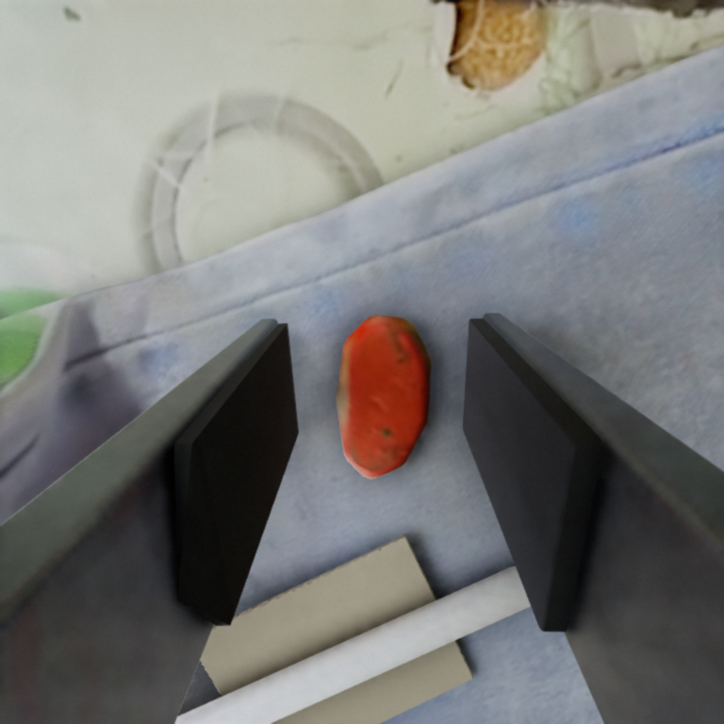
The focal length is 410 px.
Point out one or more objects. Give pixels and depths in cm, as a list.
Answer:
- white pen [499, 591]: 10.3 cm

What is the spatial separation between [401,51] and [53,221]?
0.328ft

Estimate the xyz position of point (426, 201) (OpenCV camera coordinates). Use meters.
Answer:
(0.016, -0.039, 0.098)

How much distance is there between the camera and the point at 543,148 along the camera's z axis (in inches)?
3.71

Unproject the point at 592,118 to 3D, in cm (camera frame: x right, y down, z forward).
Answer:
(5.2, -5.5, 9.2)

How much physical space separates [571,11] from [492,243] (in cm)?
5.6

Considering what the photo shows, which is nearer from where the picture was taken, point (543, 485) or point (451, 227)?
point (543, 485)

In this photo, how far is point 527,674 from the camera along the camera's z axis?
0.380ft

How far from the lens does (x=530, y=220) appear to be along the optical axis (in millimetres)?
98

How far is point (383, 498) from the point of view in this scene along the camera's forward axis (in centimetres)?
11.1

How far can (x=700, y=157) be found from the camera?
0.302ft

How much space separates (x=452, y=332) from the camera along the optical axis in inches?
4.11

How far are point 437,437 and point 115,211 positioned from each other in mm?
104

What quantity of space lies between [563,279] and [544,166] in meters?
0.03

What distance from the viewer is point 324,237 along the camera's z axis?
10.0 centimetres

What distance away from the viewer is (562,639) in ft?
0.37

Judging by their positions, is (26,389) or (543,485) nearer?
(543,485)

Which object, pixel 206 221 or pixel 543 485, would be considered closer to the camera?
pixel 543 485
